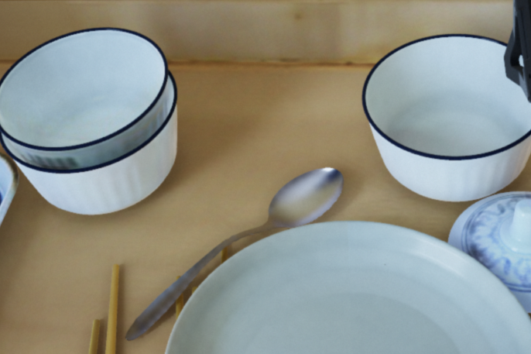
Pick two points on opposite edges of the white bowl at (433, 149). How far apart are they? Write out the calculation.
Real span ≈ 11.5 cm
Opposite edges: (403, 44), (504, 187)
Span in the image = sqrt((504 - 403)^2 + (187 - 44)^2) = 175 px
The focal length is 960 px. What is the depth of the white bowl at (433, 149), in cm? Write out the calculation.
Depth = focal length * real span / span in the image = 960 * 11.5 / 175 = 63.1 cm
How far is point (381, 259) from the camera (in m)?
0.554
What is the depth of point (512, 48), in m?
0.566
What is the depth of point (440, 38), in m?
0.628
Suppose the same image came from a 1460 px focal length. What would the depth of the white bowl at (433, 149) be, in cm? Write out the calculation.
Depth = focal length * real span / span in the image = 1460 * 11.5 / 175 = 95.9 cm
